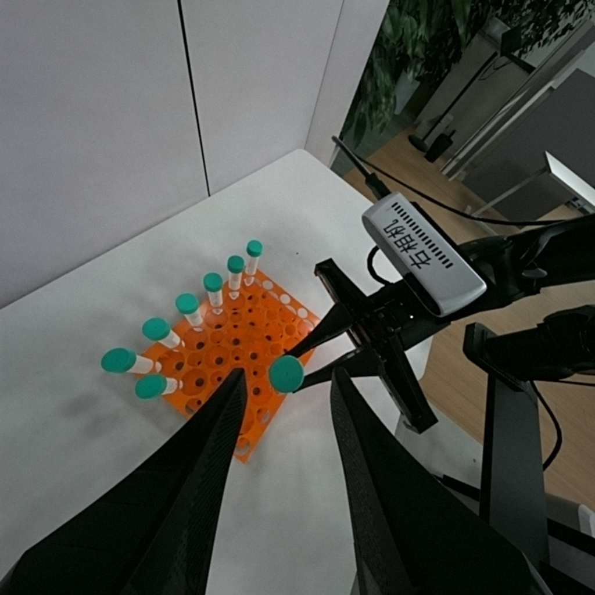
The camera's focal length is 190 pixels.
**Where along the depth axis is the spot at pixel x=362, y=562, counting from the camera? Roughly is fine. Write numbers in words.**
Two inches

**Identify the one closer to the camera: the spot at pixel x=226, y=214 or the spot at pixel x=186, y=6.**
The spot at pixel x=186, y=6

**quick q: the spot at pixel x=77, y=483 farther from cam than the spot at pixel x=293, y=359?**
Yes

